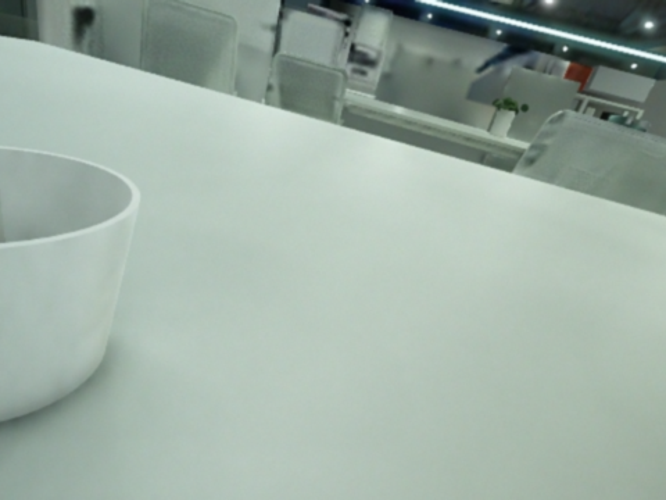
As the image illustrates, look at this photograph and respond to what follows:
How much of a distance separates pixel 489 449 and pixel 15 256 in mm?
144

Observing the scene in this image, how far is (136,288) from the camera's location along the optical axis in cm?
15.7

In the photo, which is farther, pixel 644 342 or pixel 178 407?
pixel 644 342

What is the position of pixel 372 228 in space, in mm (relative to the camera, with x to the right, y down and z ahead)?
(31, -17, 297)

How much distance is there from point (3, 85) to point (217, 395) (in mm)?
514

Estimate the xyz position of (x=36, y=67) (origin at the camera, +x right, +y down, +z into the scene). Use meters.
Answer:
(-0.470, -0.289, 0.585)

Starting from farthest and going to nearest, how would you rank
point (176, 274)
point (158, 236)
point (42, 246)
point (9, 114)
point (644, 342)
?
point (9, 114) > point (644, 342) > point (158, 236) > point (176, 274) > point (42, 246)

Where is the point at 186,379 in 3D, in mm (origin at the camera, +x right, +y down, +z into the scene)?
(-48, 43, 122)

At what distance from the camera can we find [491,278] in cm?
26.5

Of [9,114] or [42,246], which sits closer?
[42,246]

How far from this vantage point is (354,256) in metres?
0.241

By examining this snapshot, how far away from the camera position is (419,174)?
1.859 feet

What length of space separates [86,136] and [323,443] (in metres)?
0.343

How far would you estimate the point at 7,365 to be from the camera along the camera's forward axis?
0.086m

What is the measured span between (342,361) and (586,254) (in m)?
0.351

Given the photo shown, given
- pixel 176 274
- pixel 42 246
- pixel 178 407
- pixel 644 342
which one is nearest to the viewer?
pixel 42 246

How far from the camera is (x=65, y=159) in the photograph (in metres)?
0.119

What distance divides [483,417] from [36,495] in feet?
0.446

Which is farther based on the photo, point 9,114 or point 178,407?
point 9,114

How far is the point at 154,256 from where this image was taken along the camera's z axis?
183 mm

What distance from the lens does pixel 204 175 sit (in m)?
0.312

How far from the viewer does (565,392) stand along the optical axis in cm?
16.7

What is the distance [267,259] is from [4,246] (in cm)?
14.1
